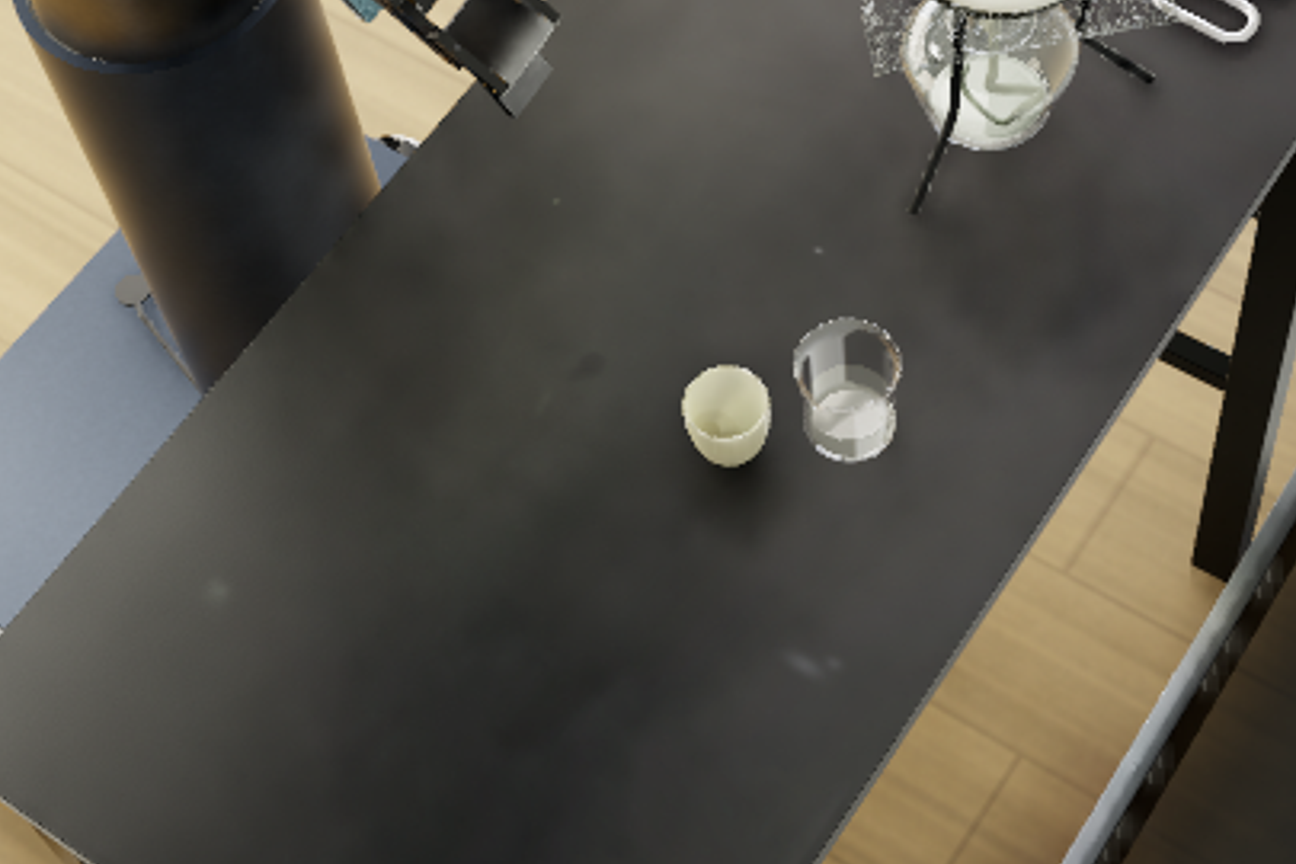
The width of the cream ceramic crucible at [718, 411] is 4 cm.
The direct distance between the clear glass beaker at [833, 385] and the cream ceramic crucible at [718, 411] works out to 6 cm.
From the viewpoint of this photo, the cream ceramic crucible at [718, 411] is 126 cm away.
